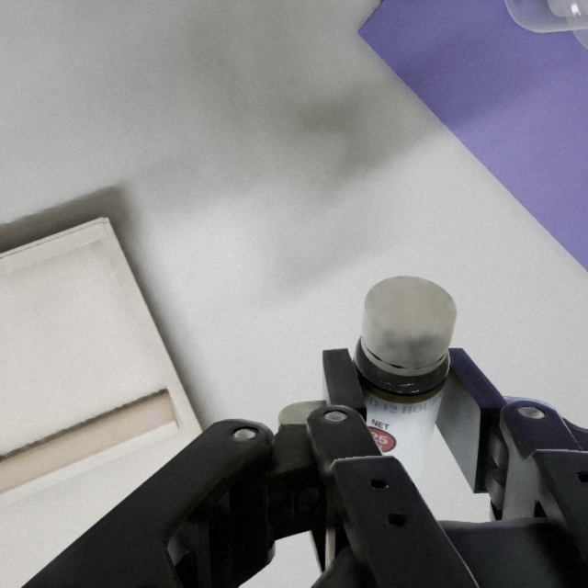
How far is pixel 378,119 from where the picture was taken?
approx. 28.1 cm
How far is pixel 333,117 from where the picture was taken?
approx. 27.5 cm
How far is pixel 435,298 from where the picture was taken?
approx. 14.6 cm
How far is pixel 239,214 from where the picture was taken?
approx. 27.6 cm
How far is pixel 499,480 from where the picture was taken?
approx. 13.1 cm
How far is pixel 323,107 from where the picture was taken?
approx. 27.3 cm
